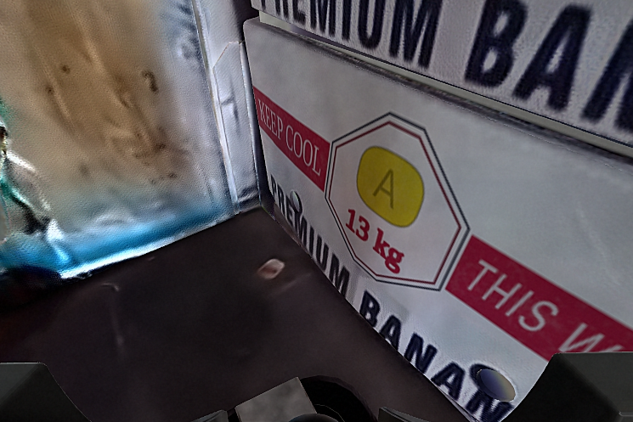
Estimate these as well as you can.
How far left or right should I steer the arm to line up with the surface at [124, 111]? left 184 mm
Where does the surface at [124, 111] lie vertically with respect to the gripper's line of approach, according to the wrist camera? up 103 mm
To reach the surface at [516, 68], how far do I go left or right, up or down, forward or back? right 104 mm, up 136 mm, forward 83 mm
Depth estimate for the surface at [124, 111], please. about 372 mm
